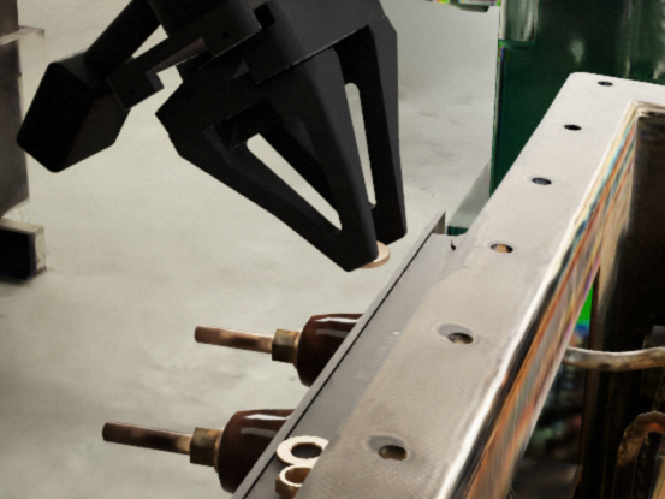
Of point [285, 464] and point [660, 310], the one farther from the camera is point [660, 310].
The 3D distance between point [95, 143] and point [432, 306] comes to 14.7 centimeters.
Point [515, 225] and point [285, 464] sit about 17.0 centimeters from each other.
